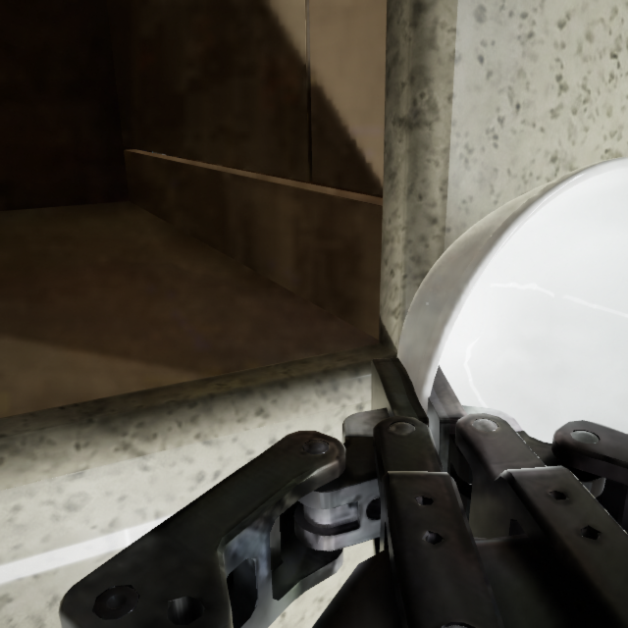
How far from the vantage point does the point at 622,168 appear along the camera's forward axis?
0.497ft

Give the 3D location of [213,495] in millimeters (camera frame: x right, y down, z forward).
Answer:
(-17, 31, 103)

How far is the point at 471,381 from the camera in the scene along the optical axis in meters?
0.224

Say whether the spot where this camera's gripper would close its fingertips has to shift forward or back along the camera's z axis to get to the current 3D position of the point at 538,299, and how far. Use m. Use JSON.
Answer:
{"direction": "forward", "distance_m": 0.053}

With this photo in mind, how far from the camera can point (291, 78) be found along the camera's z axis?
37.2 cm

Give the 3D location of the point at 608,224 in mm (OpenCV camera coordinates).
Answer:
(96, -29, 194)

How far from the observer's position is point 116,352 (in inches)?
12.63

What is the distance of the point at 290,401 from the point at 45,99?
34.07 inches

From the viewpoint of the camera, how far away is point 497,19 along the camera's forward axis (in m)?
0.208

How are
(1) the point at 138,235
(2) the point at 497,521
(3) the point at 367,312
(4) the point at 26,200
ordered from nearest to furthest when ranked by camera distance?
(2) the point at 497,521 → (3) the point at 367,312 → (1) the point at 138,235 → (4) the point at 26,200

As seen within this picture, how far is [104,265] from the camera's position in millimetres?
511

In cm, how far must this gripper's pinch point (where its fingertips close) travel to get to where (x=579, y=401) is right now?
9.1

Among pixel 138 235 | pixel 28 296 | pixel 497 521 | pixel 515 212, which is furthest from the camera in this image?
pixel 138 235

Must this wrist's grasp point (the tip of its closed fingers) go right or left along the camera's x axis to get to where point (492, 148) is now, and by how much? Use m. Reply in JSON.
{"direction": "right", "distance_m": 0.041}

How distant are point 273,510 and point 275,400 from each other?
0.372ft

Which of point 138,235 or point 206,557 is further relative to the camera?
point 138,235

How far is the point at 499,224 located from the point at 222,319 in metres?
0.248

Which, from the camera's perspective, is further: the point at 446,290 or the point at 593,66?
the point at 593,66

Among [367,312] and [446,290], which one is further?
[367,312]

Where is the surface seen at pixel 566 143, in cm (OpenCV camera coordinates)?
(10.1, -6.8, 24.0)

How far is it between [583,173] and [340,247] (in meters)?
0.213

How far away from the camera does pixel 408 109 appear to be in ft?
0.695

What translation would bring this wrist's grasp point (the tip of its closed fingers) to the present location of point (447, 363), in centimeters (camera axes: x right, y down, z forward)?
(2.4, -0.3, 4.8)

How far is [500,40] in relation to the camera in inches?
8.32

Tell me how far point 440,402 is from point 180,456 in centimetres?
10.0

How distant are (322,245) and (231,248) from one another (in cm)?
17.2

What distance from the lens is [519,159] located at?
0.231 metres
